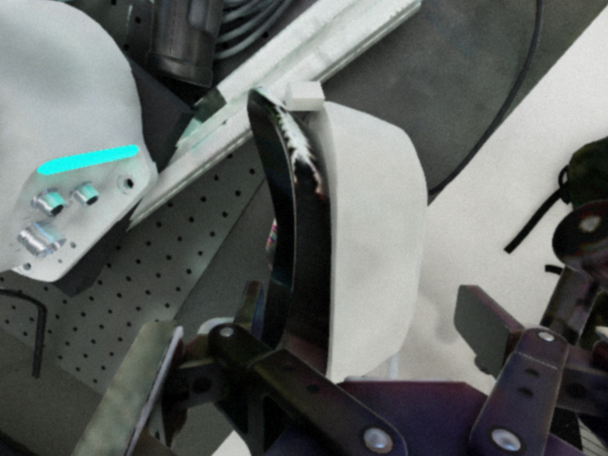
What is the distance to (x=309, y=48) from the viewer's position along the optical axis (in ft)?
0.852

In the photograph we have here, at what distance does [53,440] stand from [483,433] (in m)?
0.614

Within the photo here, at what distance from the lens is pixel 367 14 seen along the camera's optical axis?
0.238 metres

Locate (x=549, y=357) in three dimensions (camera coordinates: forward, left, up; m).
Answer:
(0.100, -0.071, -0.037)

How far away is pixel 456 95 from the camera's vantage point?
291mm

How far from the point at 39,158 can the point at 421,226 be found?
0.212 meters

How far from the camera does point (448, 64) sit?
286 millimetres

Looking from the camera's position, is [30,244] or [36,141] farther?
[30,244]

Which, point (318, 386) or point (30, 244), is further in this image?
point (30, 244)

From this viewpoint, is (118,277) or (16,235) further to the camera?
(118,277)

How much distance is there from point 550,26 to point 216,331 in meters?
0.328

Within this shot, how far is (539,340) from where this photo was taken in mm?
108

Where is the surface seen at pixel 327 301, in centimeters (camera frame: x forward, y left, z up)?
(18.8, -1.3, -4.0)

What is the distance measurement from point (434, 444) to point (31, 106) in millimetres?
232

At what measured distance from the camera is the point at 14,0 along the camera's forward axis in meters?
0.203

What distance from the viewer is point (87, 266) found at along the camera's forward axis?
30.1cm

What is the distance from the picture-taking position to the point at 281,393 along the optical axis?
79mm
